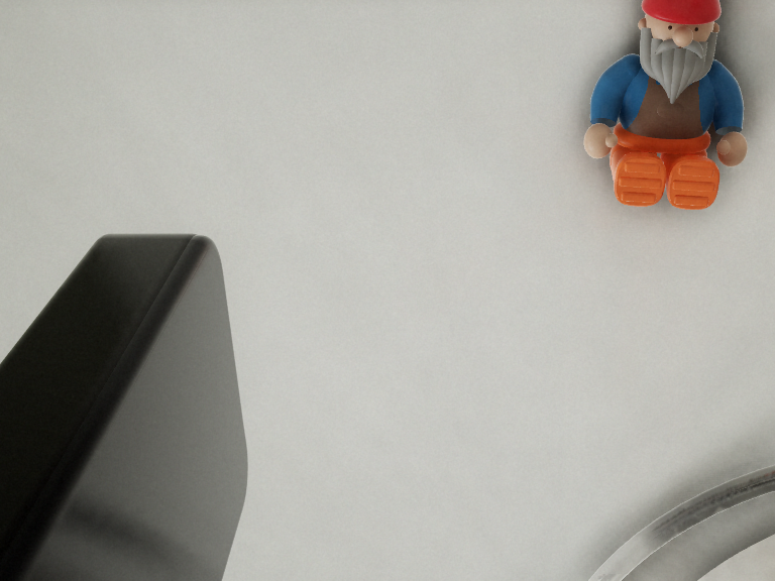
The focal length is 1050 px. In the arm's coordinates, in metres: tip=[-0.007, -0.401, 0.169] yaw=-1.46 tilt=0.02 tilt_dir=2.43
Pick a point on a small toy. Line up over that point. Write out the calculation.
Small toy: at (673, 79)
Where the gripper would land: (515, 5)
Gap right in the image ≈ 0.023 m
Gap up in the image ≈ -0.009 m
Image right, in the arm's axes = (cos(yaw), sin(yaw)) = (cos(-1.46), sin(-1.46)) = (0.111, -0.994)
Image up, in the arm's axes = (-sin(yaw), cos(yaw)) = (0.994, 0.111)
Move = gap right · image right + gap up · image up = 0.023 · (0.111, -0.994) + (-0.009) · (0.994, 0.111) = (-0.006, -0.024) m
New position = tip + move = (-0.007, -0.401) + (-0.006, -0.024) = (-0.013, -0.425) m
Distance to move = √((-0.006)² + (-0.024)²) = 0.025 m
Already lined up (within 0.02 m)? 0.025 ≥ 0.02, so no
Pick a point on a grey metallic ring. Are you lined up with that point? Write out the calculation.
Grey metallic ring: at (712, 503)
Where the gripper would land: (515, 5)
Gap right in the image ≈ 0.037 m
Gap up in the image ≈ -0.088 m
Image right, in the arm's axes = (cos(yaw), sin(yaw)) = (cos(-1.46), sin(-1.46)) = (0.111, -0.994)
Image up, in the arm's axes = (-sin(yaw), cos(yaw)) = (0.994, 0.111)
Move = gap right · image right + gap up · image up = 0.037 · (0.111, -0.994) + (-0.088) · (0.994, 0.111) = (-0.083, -0.047) m
New position = tip + move = (-0.007, -0.401) + (-0.083, -0.047) = (-0.090, -0.448) m
Distance to move = √((-0.083)² + (-0.047)²) = 0.095 m
Lined up (within 0.02 m)? 0.095 ≥ 0.02, so no
